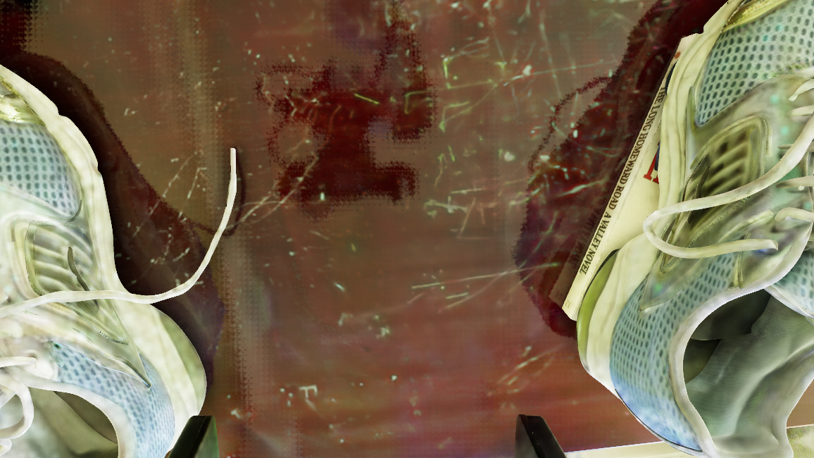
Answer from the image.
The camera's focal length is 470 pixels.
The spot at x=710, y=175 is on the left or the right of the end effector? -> right
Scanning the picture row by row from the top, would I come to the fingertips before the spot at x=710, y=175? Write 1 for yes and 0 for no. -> 0
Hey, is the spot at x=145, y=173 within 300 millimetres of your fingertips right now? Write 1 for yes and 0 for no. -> 1
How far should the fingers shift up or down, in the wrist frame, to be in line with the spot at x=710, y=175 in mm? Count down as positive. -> -68
